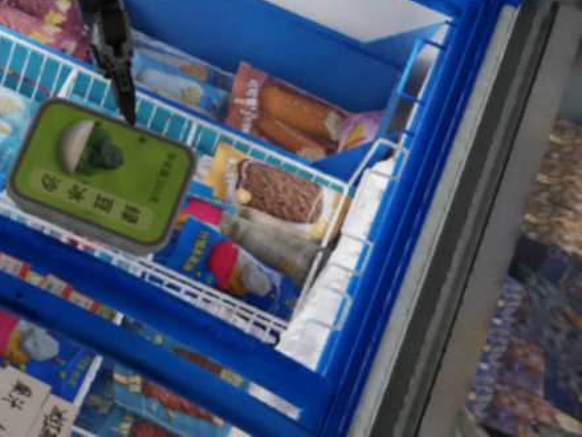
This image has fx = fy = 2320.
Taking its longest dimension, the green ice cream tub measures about 0.6 ft.
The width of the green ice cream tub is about 0.4 ft.
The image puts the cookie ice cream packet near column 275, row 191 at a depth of 9.6 ft.
